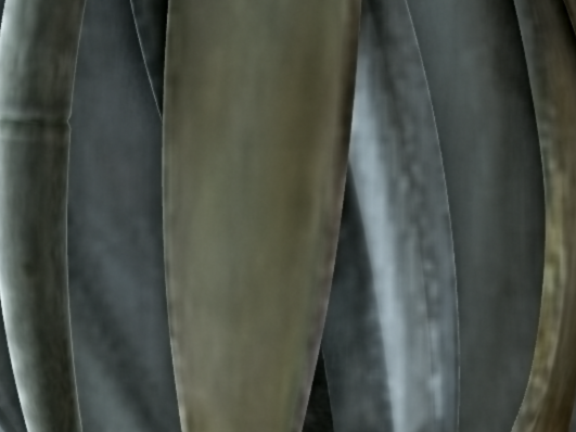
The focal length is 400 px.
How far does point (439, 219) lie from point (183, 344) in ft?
0.14

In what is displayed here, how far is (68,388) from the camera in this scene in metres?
0.05

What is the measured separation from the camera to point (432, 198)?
61 mm

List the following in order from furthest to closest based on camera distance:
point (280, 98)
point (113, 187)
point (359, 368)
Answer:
1. point (359, 368)
2. point (113, 187)
3. point (280, 98)

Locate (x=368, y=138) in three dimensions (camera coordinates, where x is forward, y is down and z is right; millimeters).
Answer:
(75, -15, 15)

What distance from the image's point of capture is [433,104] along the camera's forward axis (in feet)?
0.32

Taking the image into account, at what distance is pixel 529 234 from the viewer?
4.28 inches

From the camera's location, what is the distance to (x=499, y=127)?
0.10 meters

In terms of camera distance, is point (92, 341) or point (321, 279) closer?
point (321, 279)

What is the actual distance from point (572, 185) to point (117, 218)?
0.11m

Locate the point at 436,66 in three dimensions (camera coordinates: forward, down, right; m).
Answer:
(0.094, -0.038, 0.038)

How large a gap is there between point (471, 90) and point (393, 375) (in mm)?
80

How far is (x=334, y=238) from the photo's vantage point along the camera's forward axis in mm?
49

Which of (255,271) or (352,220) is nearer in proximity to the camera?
(255,271)

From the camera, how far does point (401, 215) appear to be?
6.9 centimetres

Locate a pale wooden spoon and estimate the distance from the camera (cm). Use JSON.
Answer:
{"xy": [21, 243], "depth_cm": 4.4}

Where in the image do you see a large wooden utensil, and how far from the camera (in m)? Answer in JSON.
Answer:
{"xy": [245, 205], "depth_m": 0.048}

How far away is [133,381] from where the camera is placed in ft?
0.36

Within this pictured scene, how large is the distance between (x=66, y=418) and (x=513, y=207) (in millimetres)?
121
